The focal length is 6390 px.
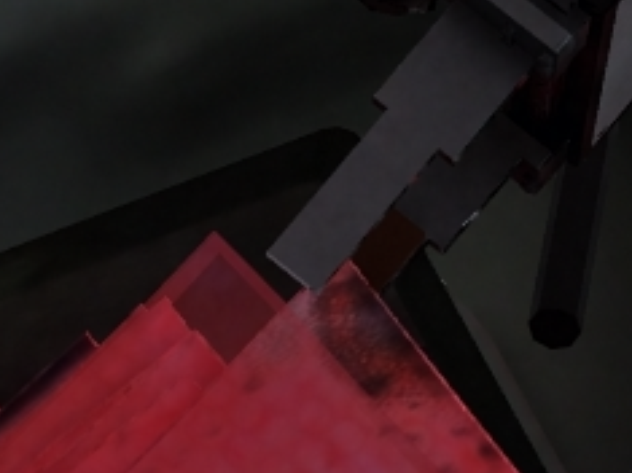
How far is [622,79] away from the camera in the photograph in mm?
1674

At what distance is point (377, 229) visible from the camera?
167.4cm

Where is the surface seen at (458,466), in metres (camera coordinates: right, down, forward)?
(0.036, 0.058, 1.619)

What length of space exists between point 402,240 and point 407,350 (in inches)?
2.18

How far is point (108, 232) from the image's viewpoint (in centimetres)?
226.5

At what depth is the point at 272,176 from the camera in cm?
227.1

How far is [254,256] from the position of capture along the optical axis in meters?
2.330

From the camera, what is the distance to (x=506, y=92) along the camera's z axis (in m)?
1.596

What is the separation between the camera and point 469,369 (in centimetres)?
225.3

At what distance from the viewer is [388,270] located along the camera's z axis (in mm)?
1672

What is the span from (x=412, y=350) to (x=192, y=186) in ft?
2.129

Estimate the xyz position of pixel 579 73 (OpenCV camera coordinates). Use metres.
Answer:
(0.067, -0.042, 1.636)

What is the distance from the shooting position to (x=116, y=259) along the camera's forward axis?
7.445 feet

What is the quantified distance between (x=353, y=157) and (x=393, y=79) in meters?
0.022

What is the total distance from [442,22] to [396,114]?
26 mm

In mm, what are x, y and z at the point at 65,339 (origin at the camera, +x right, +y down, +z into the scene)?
(-91, 38, 2336)
